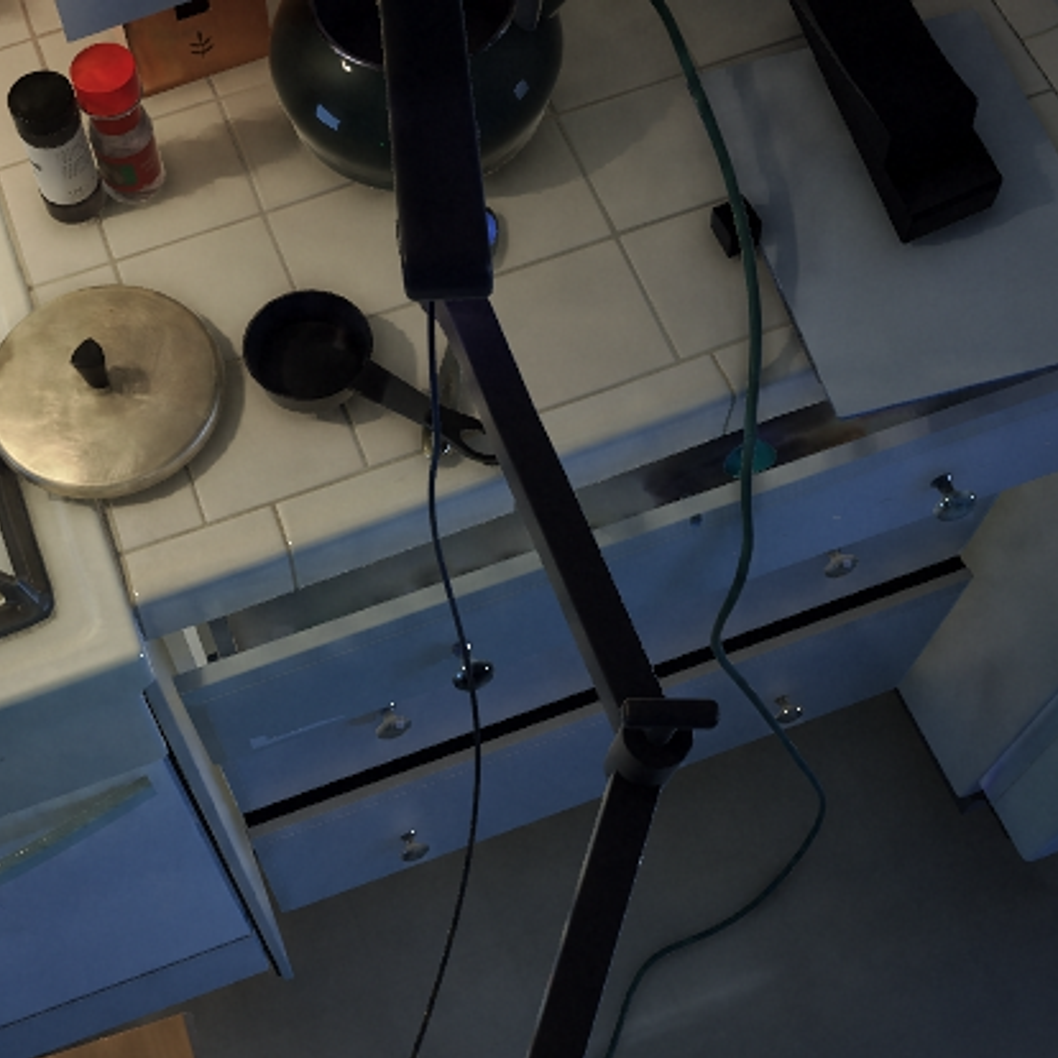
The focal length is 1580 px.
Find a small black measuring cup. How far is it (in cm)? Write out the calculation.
Pixel: (313, 346)
Edges: (333, 408), (348, 301)
Size in pixels = √((348 − 333)² + (408 − 301)²) = 108 px
Physical size ≈ 7.5 cm
Distance = focal length × physical size / size in pixels = 1580 × 7.5 / 108 = 109.7 cm
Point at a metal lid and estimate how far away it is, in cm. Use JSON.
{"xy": [72, 433], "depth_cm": 103.1}
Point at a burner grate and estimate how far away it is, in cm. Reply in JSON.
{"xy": [37, 599], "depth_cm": 99.8}
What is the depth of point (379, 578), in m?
1.110
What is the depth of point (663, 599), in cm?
116.8
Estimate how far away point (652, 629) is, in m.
1.418
